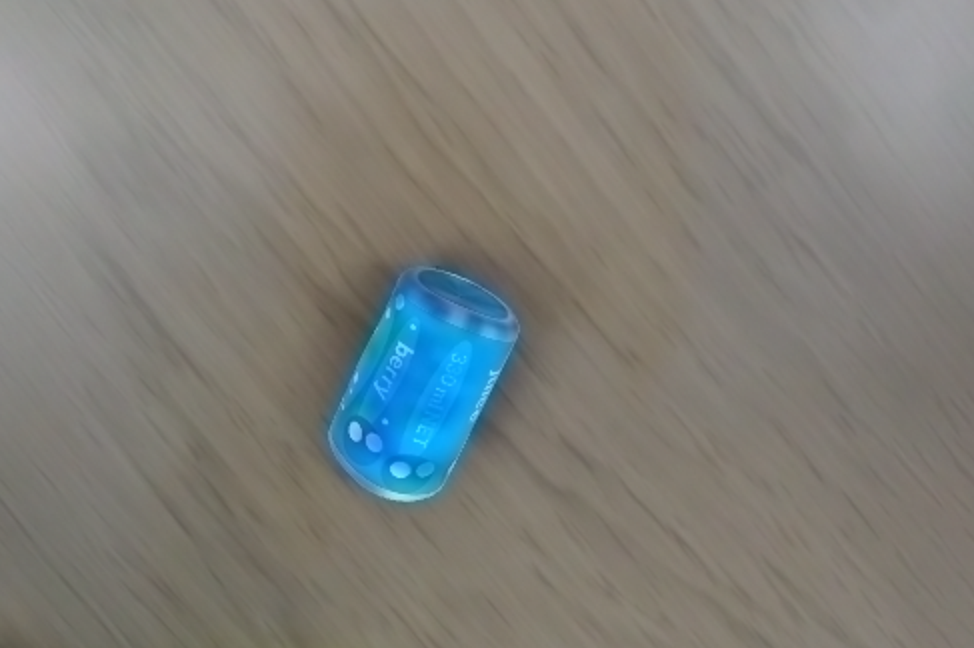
The blue cylinder — real length? (in cm) -> I'd guess 3.8 centimeters.
How about the blue cylinder, does it exceed 4.5 centimeters across? -> no
How far does the blue cylinder lie from the point of view of this shot? (in cm) -> It's 18.3 centimeters away.
